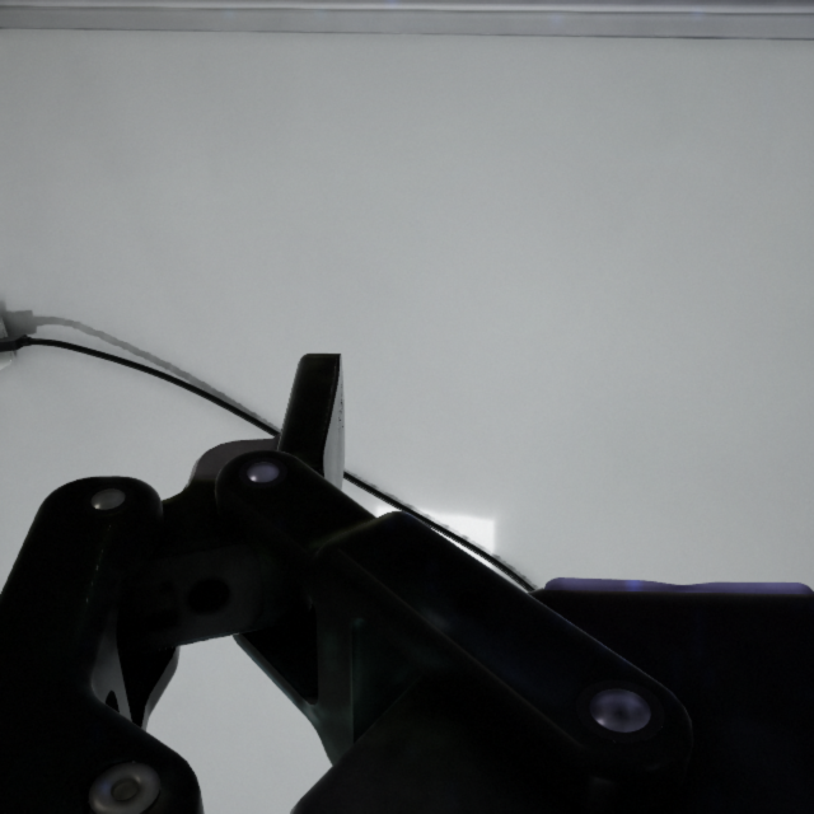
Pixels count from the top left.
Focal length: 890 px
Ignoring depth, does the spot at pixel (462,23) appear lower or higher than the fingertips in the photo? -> Higher.
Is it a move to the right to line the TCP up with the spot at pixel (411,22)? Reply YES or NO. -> NO.
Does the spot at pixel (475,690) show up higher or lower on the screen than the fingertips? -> Lower.
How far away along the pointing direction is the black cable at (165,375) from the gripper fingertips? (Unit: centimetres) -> 30.8
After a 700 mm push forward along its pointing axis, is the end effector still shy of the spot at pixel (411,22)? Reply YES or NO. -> NO.
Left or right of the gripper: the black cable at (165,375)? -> left
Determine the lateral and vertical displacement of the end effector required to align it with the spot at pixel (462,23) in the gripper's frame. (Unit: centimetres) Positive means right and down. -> [-0.9, -3.5]
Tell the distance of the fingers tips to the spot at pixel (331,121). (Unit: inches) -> 12.5
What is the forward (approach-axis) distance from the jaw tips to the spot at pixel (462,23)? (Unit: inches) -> 11.8
